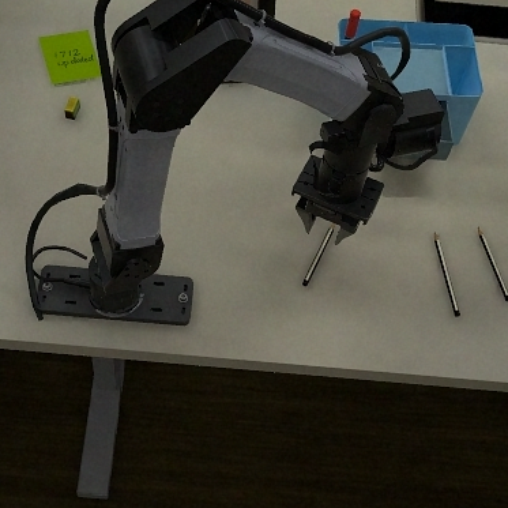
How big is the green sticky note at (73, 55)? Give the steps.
Physical span: about 7.7 cm
Edge pixels: (45, 60), (95, 52)
Span in the image = sqrt((95 - 45)^2 + (60 - 52)^2) = 51 px
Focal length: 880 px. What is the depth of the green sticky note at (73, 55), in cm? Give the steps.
Distance from the camera = focal length * physical span / span in the image = 880 * 7.7 / 51 = 132.9 cm
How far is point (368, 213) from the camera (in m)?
1.070
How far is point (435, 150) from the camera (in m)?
1.013
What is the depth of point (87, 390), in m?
2.136
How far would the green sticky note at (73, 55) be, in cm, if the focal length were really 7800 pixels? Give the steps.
Distance from the camera = focal length * physical span / span in the image = 7800 * 7.7 / 51 = 1177.6 cm
